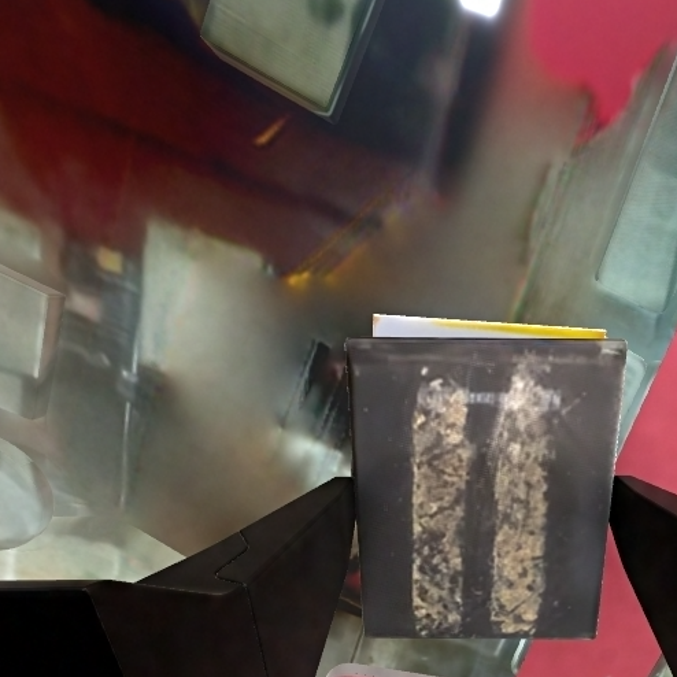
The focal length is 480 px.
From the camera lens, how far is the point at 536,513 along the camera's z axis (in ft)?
0.32

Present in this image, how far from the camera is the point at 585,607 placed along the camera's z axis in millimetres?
93

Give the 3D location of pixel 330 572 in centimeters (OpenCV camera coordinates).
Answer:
(-0.2, 4.7, 8.6)

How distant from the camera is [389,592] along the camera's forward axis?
0.345ft

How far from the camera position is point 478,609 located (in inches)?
3.93

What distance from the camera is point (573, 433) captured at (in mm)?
95

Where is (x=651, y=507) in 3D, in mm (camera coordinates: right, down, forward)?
(59, 32, 75)

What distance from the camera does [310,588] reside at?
3.03 inches

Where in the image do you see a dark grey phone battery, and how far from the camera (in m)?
[462, 491], 0.101 m

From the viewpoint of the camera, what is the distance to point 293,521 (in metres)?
0.08

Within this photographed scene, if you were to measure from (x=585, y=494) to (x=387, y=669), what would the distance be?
9.6cm

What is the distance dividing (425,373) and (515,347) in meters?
0.02

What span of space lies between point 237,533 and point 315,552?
1.4 cm

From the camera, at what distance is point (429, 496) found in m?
0.10

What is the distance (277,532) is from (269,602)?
0.01 metres
